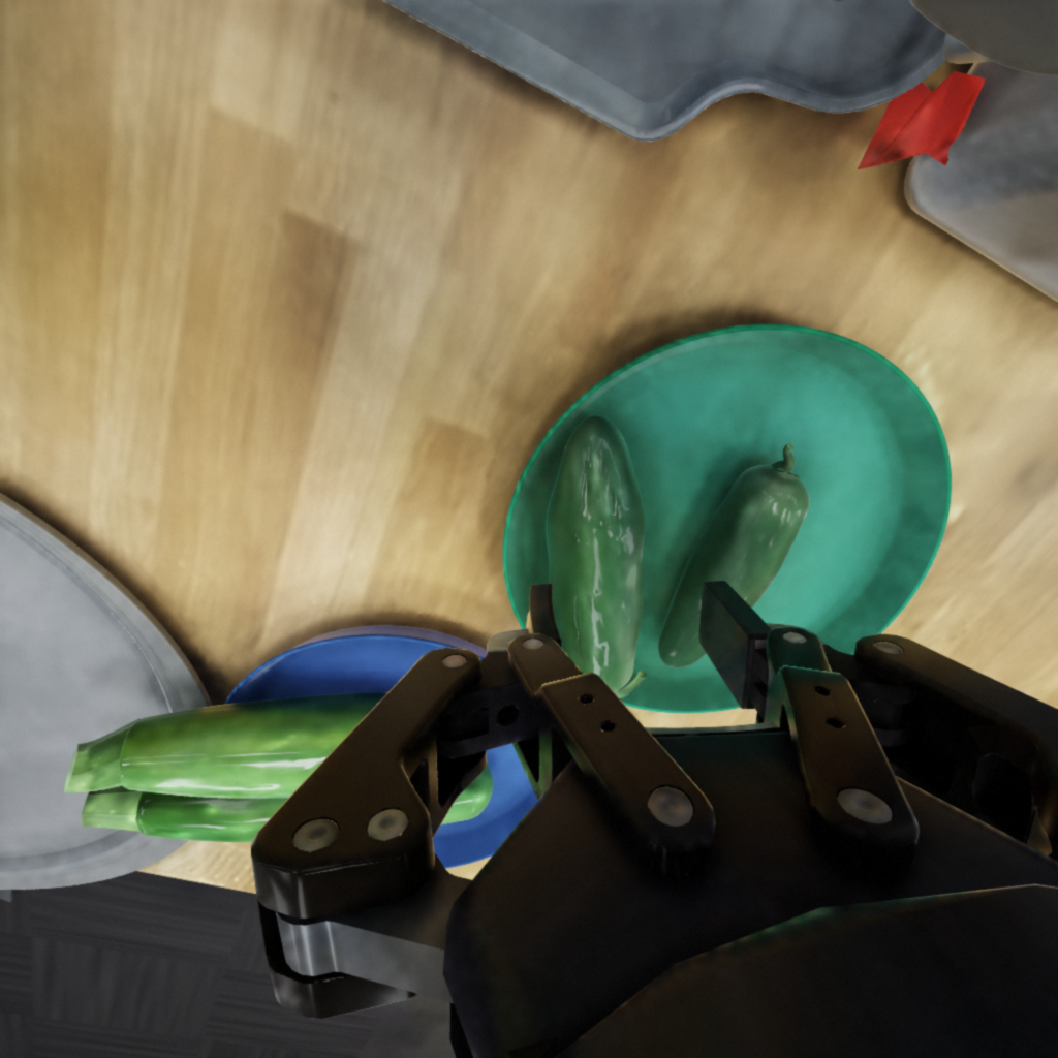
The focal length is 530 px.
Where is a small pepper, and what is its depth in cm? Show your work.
Location: (737, 548)
Opposite edges: (700, 537), (771, 581)
Span in the image = √((771 - 700)² + (581 - 537)²) = 84 px
Actual span ≈ 3.3 cm
Distance = focal length · actual span / span in the image = 530 · 3.3 / 84 = 20.8 cm
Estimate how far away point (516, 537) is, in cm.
22.6
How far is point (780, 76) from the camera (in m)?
0.145
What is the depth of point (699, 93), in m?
0.146
